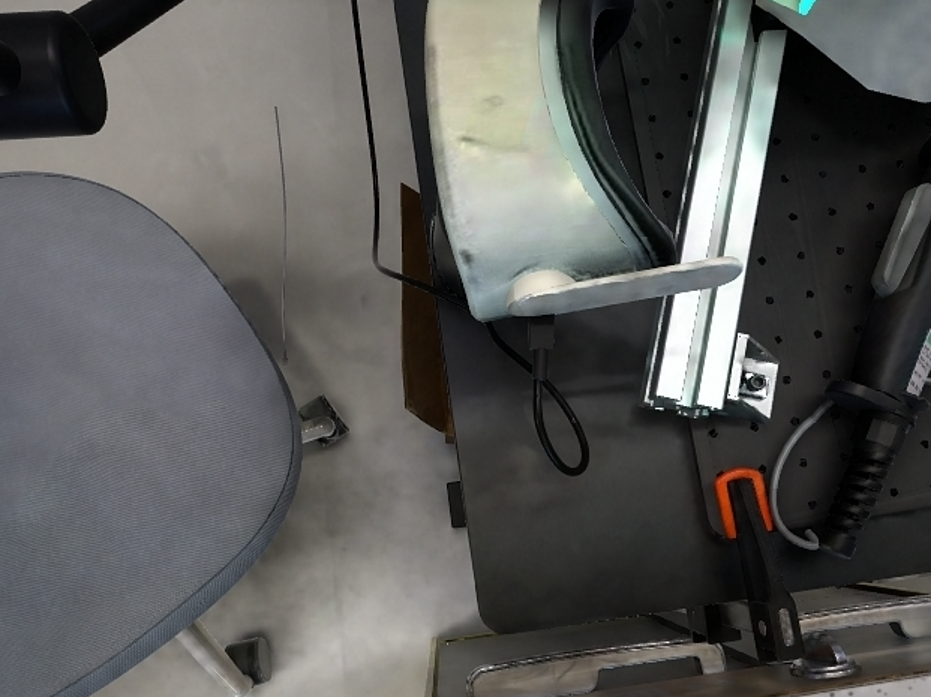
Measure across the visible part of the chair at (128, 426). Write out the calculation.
Real span ≈ 44.2 cm
Edge pixels: (128, 195), (128, 671)
Span in pixels = 671 - 195 = 476 px
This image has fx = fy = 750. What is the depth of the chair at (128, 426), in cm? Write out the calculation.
Depth = focal length * real span / span in pixels = 750 * 44.2 / 476 = 69.6 cm
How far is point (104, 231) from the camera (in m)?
0.707
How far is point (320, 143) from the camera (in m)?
1.199
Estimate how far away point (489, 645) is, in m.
1.013
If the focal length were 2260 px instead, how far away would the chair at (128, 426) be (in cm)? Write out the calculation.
Depth = focal length * real span / span in pixels = 2260 * 44.2 / 476 = 209.9 cm
